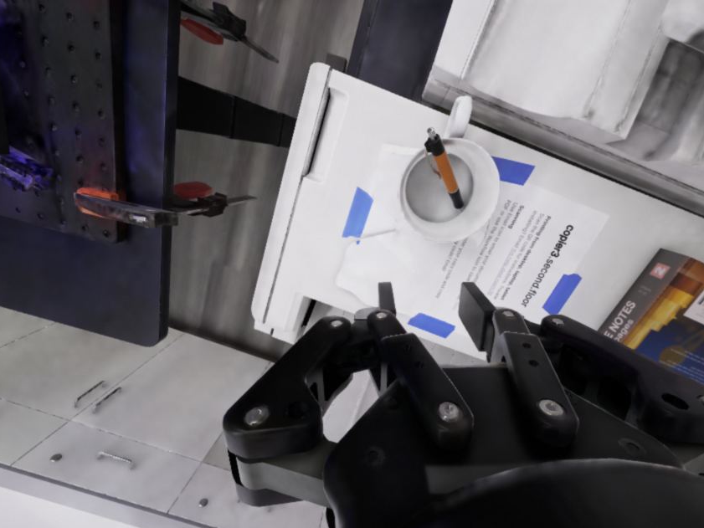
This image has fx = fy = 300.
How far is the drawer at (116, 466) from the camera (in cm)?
90.2
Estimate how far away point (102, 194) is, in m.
0.316
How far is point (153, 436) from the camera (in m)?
1.043
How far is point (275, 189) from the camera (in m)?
1.358
